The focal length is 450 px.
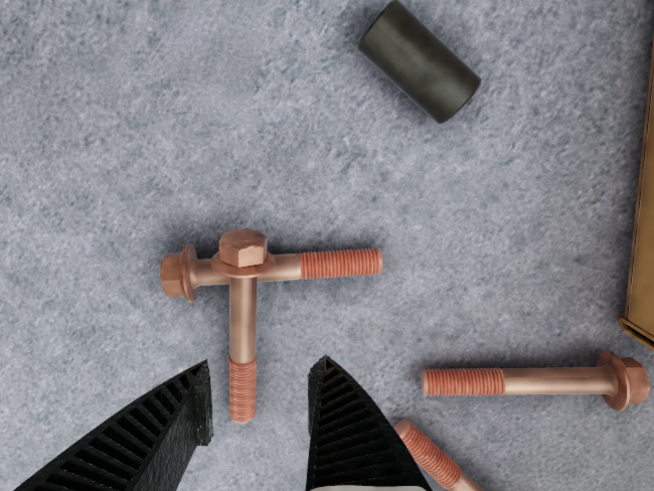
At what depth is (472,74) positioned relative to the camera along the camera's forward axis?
13.5 cm

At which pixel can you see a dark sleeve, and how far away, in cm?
(404, 52), 13.1 cm

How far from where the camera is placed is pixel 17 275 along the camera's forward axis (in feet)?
0.54

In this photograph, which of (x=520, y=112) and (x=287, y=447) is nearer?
(x=520, y=112)

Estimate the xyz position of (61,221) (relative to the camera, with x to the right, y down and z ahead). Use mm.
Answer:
(-95, -9, 159)

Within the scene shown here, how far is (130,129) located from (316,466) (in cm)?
12.5

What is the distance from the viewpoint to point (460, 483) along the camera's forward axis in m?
0.17

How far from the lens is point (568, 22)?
0.15m

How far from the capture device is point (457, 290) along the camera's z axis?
166mm

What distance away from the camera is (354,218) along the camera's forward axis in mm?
160

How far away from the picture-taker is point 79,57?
0.15 metres

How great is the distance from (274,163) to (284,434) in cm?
10.5

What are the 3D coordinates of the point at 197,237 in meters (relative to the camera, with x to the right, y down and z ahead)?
(-0.046, -0.003, 0.161)

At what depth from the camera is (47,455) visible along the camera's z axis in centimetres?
17.9

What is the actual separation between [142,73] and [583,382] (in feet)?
0.60

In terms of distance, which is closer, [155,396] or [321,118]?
[155,396]

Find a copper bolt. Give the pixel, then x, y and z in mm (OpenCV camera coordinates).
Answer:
[239, 249], at (-26, 1, 133)
